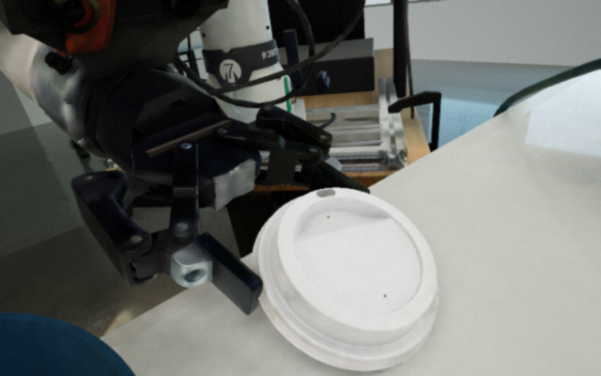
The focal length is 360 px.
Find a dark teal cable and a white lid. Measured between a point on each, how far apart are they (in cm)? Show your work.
Dark teal cable: pixel (579, 71), depth ≈ 29.2 cm
White lid: pixel (354, 315), depth ≈ 13.8 cm
Offset across the image ≈ 25.4 cm
Depth offset = 29.2 - 13.8 = 15.4 cm
Distance = √(offset across the image² + depth offset²) = √(25.4² + 15.4²) = 29.7 cm
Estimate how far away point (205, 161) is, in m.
0.20
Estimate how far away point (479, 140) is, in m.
0.34
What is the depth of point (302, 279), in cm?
14.3
